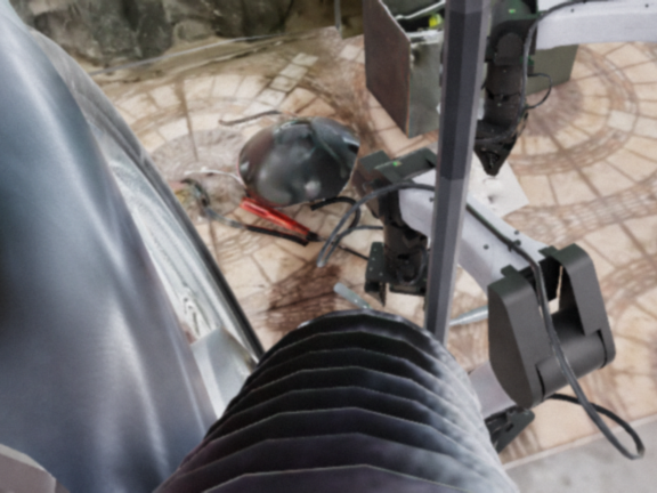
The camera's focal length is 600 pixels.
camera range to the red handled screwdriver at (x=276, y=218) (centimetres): 115.9
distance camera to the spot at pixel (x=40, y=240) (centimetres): 15.5
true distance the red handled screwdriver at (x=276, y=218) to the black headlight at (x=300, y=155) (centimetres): 13.5
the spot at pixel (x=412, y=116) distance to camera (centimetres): 125.8
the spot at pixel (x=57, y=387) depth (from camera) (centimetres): 13.6
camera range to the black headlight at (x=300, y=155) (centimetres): 110.5
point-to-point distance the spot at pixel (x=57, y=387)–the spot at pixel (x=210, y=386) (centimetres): 35.2
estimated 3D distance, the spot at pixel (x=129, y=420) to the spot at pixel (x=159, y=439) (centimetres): 1.3
